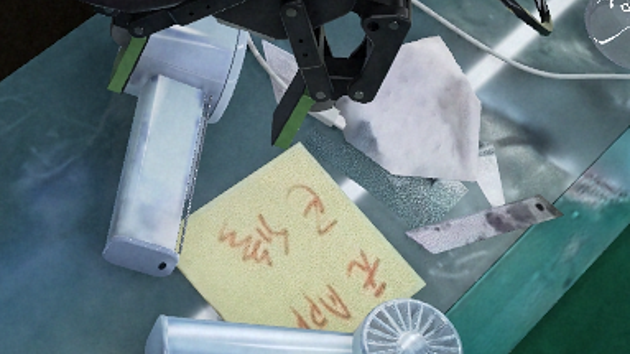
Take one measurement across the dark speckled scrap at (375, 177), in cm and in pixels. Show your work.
True size ≈ 9.2 cm
Edge pixels: (302, 145), (448, 209)
Size in the image = sqrt((448 - 302)^2 + (209 - 145)^2) = 159 px
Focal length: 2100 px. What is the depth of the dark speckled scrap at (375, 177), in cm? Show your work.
Depth = focal length * true size / size in the image = 2100 * 9.2 / 159 = 121.5 cm
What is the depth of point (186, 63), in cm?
111.0
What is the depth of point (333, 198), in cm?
116.0
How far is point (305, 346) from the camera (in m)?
1.046
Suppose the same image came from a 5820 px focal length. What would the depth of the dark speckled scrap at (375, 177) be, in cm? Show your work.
Depth = focal length * true size / size in the image = 5820 * 9.2 / 159 = 336.8 cm
